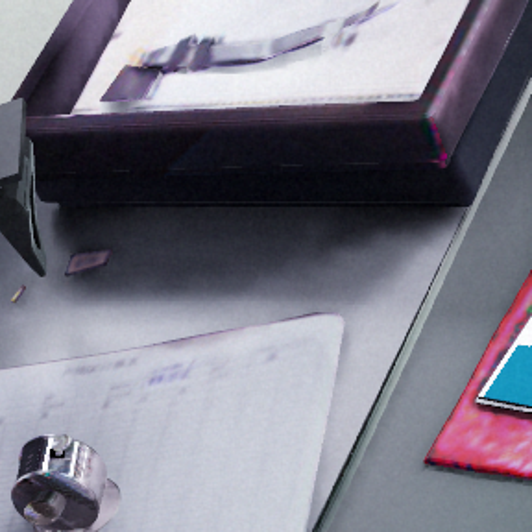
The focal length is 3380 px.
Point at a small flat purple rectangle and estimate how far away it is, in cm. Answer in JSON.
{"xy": [85, 263], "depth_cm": 201.5}
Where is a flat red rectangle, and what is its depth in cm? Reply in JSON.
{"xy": [494, 438], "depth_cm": 177.9}
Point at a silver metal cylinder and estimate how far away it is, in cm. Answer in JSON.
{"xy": [74, 501], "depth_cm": 182.3}
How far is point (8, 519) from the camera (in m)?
1.874
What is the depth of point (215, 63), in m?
2.009
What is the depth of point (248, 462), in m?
1.831
